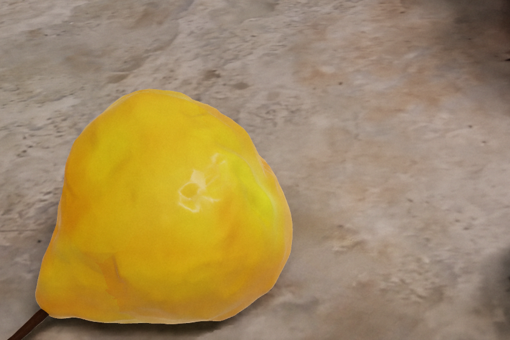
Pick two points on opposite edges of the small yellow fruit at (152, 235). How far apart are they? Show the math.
True size ~ 5.3 cm
Edge pixels: (58, 204), (278, 277)
Size in the image = sqrt((278 - 58)**2 + (277 - 204)**2) = 232 px
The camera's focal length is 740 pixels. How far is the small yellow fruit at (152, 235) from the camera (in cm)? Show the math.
Distance = focal length * true size / size in the image = 740 * 5.3 / 232 = 16.9 cm
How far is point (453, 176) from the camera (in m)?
0.235
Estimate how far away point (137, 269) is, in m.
0.155
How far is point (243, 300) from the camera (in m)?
0.172
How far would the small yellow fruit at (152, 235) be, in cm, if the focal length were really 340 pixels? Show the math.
Distance = focal length * true size / size in the image = 340 * 5.3 / 232 = 7.8 cm
